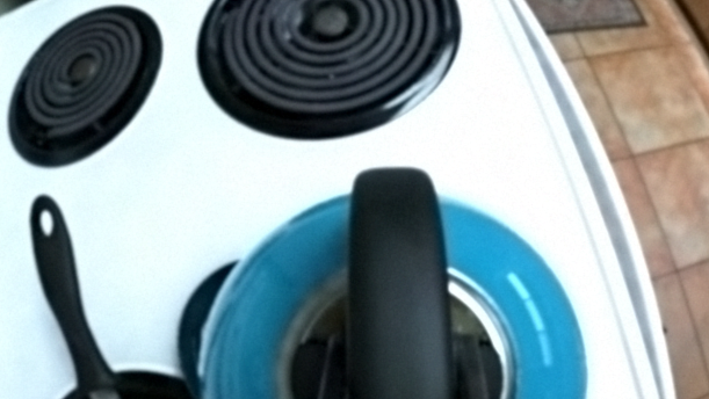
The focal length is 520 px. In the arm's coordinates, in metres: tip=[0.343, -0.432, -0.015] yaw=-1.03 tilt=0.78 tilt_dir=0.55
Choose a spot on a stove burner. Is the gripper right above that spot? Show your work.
Stove burner: at (328, 23)
Going straight down, the gripper lands at: (403, 363)
Offset right in the image: about -0.067 m
Offset up in the image: about 0.293 m
Image right, in the arm's axes = (cos(yaw), sin(yaw)) = (cos(-1.03), sin(-1.03)) = (0.515, -0.857)
Image up, in the arm's axes = (-sin(yaw), cos(yaw)) = (0.857, 0.515)
Move = offset right * image right + offset up * image up = -0.067 * (0.515, -0.857) + 0.293 * (0.857, 0.515) = (0.217, 0.208) m
Goal = tip + move = (0.343, -0.432) + (0.217, 0.208) = (0.560, -0.224) m
Length of the move = sqrt(0.217^2 + 0.208^2) = 0.301 m
Lined up (within 0.02 m)? 0.301 >= 0.02, so no
